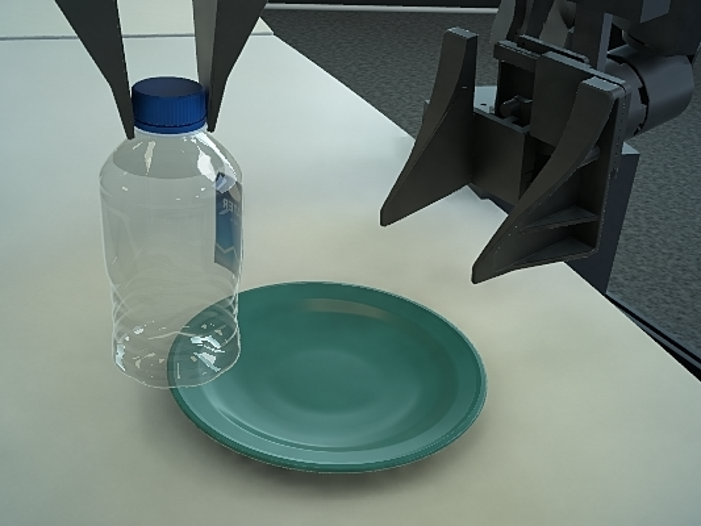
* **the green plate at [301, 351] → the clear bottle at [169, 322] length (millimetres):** 137
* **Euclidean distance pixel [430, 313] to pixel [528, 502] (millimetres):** 146
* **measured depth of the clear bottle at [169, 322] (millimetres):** 396
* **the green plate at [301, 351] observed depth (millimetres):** 521
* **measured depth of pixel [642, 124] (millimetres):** 564
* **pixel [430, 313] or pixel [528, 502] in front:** pixel [528, 502]
